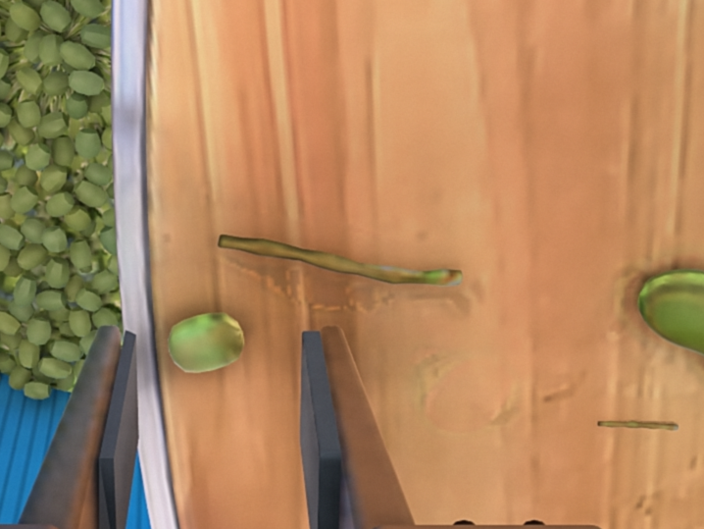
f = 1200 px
How broad is the pale green loose bean at (221,335)? Answer: 14 mm
How far away does the pale green loose bean at (221,335) sit from the point where this was shot? Answer: 211 mm
What distance separates the twig at (229,242) from the camera? Answer: 209 mm
